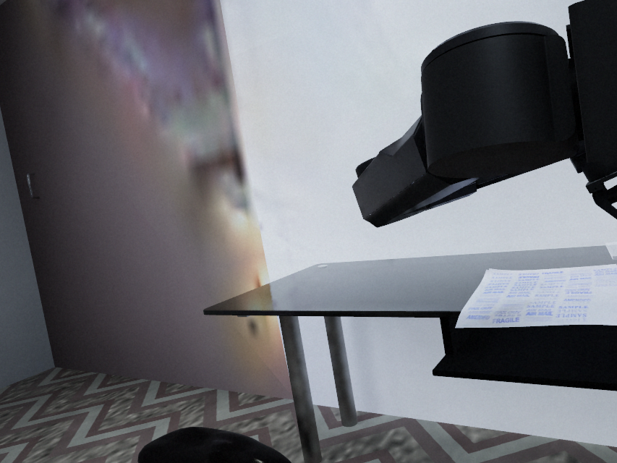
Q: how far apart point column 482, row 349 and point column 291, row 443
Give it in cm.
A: About 74cm.
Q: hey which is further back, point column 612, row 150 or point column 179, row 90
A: Point column 179, row 90.
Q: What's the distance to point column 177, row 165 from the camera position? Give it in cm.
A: About 179cm.
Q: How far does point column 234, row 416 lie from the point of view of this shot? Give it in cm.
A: About 160cm.
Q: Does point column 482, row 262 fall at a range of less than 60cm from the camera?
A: No.
